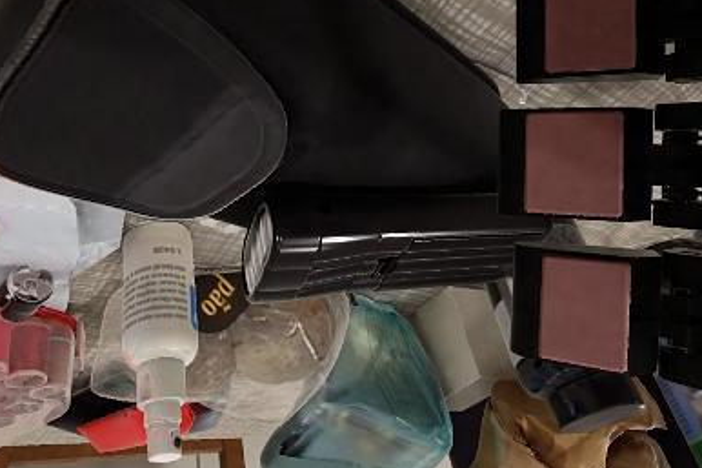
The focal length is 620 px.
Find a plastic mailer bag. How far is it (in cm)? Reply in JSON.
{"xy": [80, 239], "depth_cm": 31.1}
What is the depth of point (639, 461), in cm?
39.0
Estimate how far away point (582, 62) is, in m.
0.139
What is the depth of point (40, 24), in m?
0.130
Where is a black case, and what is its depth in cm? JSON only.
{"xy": [235, 11], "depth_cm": 15.2}
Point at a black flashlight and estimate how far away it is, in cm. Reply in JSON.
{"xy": [288, 246], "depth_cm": 18.5}
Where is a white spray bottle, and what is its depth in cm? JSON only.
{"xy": [151, 305], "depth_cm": 29.3}
